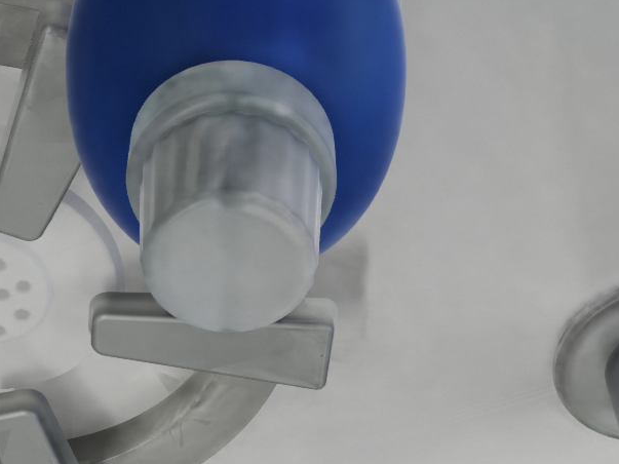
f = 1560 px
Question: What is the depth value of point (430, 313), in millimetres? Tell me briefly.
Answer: 335 millimetres, roughly.

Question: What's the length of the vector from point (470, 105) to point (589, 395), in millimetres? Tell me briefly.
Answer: Just about 78 millimetres.

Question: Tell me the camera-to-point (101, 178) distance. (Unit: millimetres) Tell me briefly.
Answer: 198 millimetres from the camera.

